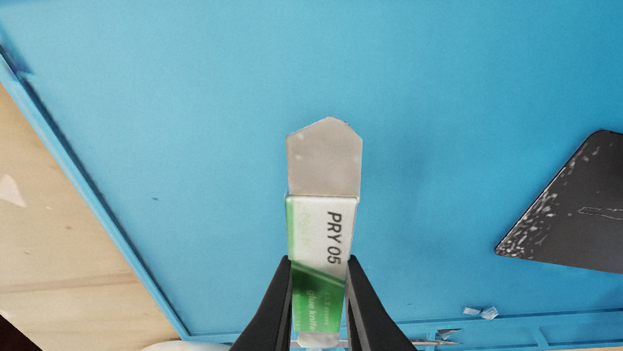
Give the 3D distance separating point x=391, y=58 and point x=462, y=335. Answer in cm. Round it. 19cm.
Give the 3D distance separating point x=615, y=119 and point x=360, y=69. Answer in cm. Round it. 10cm.
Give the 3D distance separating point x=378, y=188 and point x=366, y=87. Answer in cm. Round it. 5cm.
